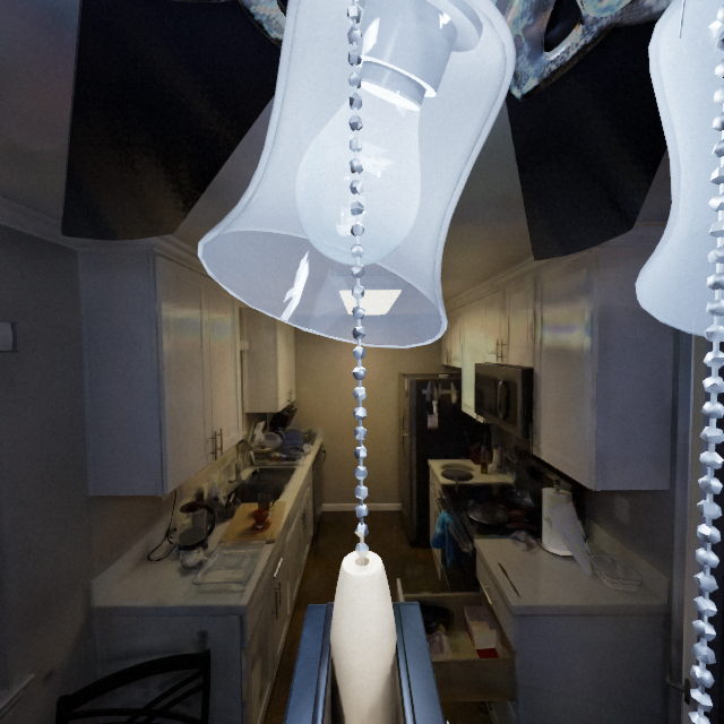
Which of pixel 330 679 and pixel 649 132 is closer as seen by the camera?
pixel 330 679

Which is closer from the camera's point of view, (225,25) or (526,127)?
(225,25)

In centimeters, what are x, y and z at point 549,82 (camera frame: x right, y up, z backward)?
(13.0, 19.4, -22.8)

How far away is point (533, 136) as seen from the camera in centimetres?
29.1

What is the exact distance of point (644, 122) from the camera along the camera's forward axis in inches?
11.66

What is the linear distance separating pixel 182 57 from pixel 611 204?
50.2 cm

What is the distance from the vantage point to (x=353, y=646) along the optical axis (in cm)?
6.5

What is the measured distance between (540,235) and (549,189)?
136 mm

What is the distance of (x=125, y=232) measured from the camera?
0.497 m

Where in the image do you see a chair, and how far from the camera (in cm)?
[171, 665], 117.6 cm

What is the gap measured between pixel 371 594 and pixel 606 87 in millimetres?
367

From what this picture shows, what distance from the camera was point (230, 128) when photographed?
1.001 feet

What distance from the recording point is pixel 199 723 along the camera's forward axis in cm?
115.5

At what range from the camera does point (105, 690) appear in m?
1.103

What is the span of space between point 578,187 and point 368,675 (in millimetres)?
486

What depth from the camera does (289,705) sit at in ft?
0.192

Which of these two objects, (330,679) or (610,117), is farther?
(610,117)

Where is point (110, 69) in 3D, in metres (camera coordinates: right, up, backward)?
(-0.164, 0.191, -0.215)

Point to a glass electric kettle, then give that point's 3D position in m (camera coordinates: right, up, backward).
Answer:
[188,518], at (-0.879, -0.793, -1.666)
